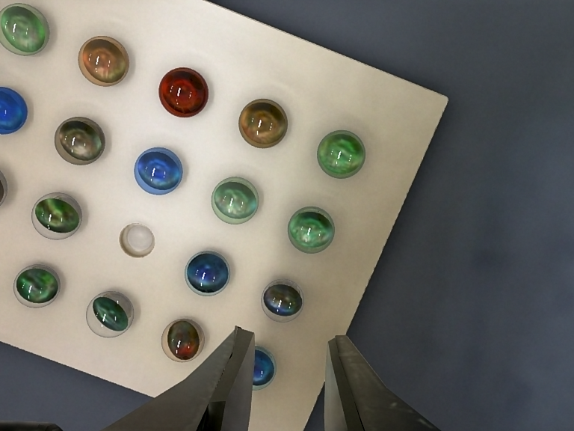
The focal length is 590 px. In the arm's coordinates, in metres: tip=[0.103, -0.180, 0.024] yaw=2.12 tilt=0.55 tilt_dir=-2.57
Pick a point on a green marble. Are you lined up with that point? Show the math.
Green marble: at (234, 197)
Where the gripper would land: (293, 269)
Error right in the picture ≈ -0.017 m
Error up in the picture ≈ 0.023 m
Picture right, in the arm's axes = (cos(yaw), sin(yaw)) = (cos(2.12), sin(2.12)) = (-0.522, 0.853)
Picture up, in the arm's axes = (-sin(yaw), cos(yaw)) = (-0.853, -0.522)
Move = error right * picture right + error up * picture up = -0.017 * (-0.522, 0.853) + 0.023 * (-0.853, -0.522) = (-0.011, -0.027) m
Goal = tip + move = (0.103, -0.180) + (-0.011, -0.027) = (0.092, -0.207) m
Length of the move = sqrt((-0.011)^2 + (-0.027)^2) = 0.029 m
Lined up (within 0.02 m)? 0.029 >= 0.02, so no
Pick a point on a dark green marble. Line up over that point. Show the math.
Dark green marble: at (37, 294)
Where the gripper would land: (293, 269)
Error right in the picture ≈ -0.076 m
Error up in the picture ≈ -0.010 m
Picture right, in the arm's axes = (cos(yaw), sin(yaw)) = (cos(2.12), sin(2.12)) = (-0.522, 0.853)
Picture up, in the arm's axes = (-sin(yaw), cos(yaw)) = (-0.853, -0.522)
Move = error right * picture right + error up * picture up = -0.076 * (-0.522, 0.853) + (-0.010) * (-0.853, -0.522) = (0.048, -0.060) m
Goal = tip + move = (0.103, -0.180) + (0.048, -0.060) = (0.151, -0.240) m
Length of the move = sqrt(0.048^2 + (-0.060)^2) = 0.077 m
Lined up before moving (within 0.02 m)? 0.077 >= 0.02, so no
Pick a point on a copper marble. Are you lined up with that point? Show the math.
Copper marble: at (110, 61)
Where the gripper would land: (293, 269)
Error right in the picture ≈ -0.053 m
Error up in the picture ≈ 0.061 m
Picture right, in the arm's axes = (cos(yaw), sin(yaw)) = (cos(2.12), sin(2.12)) = (-0.522, 0.853)
Picture up, in the arm's axes = (-sin(yaw), cos(yaw)) = (-0.853, -0.522)
Move = error right * picture right + error up * picture up = -0.053 * (-0.522, 0.853) + 0.061 * (-0.853, -0.522) = (-0.024, -0.077) m
Goal = tip + move = (0.103, -0.180) + (-0.024, -0.077) = (0.079, -0.257) m
Length of the move = sqrt((-0.024)^2 + (-0.077)^2) = 0.081 m
Lined up (within 0.02 m)? 0.081 >= 0.02, so no
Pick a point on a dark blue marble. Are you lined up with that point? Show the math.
Dark blue marble: at (211, 271)
Where the gripper would land: (293, 269)
Error right in the picture ≈ -0.024 m
Error up in the picture ≈ 0.002 m
Picture right, in the arm's axes = (cos(yaw), sin(yaw)) = (cos(2.12), sin(2.12)) = (-0.522, 0.853)
Picture up, in the arm's axes = (-sin(yaw), cos(yaw)) = (-0.853, -0.522)
Move = error right * picture right + error up * picture up = -0.024 * (-0.522, 0.853) + 0.002 * (-0.853, -0.522) = (0.011, -0.022) m
Goal = tip + move = (0.103, -0.180) + (0.011, -0.022) = (0.114, -0.202) m
Length of the move = sqrt(0.011^2 + (-0.022)^2) = 0.025 m
Lined up (within 0.02 m)? 0.025 >= 0.02, so no
